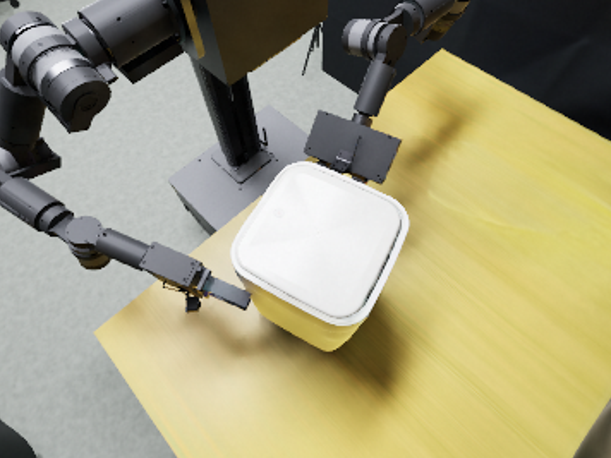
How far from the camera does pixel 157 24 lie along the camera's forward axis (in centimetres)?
58.9

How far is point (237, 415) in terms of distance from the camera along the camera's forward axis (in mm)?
720

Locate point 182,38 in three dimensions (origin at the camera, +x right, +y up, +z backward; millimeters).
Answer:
(-216, 330, -629)

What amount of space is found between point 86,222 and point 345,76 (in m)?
1.722

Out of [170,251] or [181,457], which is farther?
[181,457]

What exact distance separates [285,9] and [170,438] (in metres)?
0.847

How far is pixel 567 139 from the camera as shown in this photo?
3.249 feet

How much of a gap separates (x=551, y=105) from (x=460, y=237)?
81.6 cm

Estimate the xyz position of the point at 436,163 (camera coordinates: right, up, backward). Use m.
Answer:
(0.324, 0.167, -0.965)

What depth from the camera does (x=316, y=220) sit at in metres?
0.561

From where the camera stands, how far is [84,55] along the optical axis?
1.880 feet

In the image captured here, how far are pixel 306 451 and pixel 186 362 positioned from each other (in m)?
0.286

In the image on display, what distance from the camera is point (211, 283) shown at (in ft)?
1.988

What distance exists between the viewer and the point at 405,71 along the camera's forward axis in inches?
67.31

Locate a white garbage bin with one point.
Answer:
[311, 253]

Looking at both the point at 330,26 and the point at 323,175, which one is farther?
the point at 330,26

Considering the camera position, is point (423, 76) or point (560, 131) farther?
point (423, 76)

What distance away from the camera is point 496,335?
78.1cm
